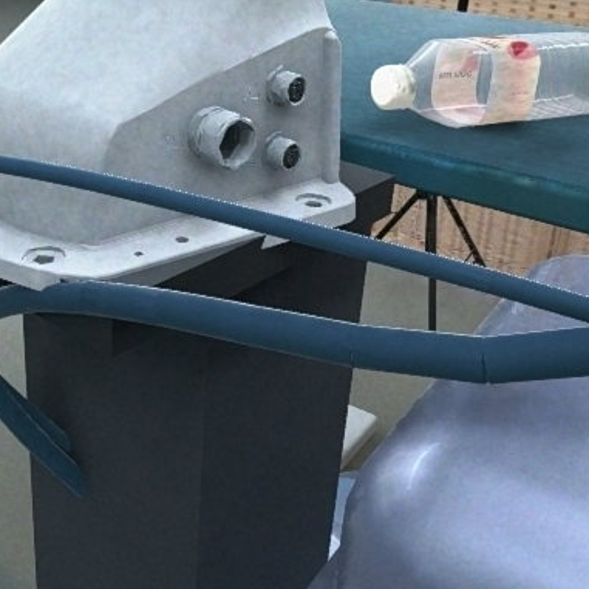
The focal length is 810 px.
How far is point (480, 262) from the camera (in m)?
1.827
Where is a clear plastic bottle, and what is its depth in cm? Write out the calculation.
Pixel: (586, 62)
Edge pixels: (518, 34), (523, 120)
Span in the image = √((523 − 518)² + (120 − 34)²) = 86 px
Physical span ≈ 6.6 cm
Distance = focal length × physical span / span in the image = 810 × 6.6 / 86 = 62.2 cm
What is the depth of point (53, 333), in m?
0.450
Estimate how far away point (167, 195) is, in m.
0.250
